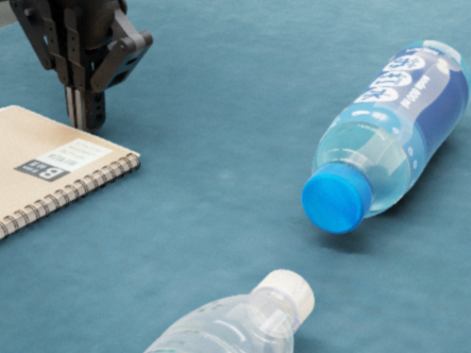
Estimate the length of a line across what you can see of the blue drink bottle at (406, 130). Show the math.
True size ≈ 6.4 cm
Edge pixels: (360, 93), (434, 153)
Size in the image = √((434 - 360)² + (153 - 93)²) = 95 px
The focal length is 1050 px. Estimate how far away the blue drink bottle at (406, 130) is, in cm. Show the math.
Distance from the camera = focal length × true size / size in the image = 1050 × 6.4 / 95 = 70.7 cm
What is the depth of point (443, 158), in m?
0.77
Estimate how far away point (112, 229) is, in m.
0.69
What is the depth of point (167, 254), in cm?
65.8
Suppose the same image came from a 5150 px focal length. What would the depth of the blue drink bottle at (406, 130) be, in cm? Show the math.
Distance from the camera = focal length × true size / size in the image = 5150 × 6.4 / 95 = 346.9 cm
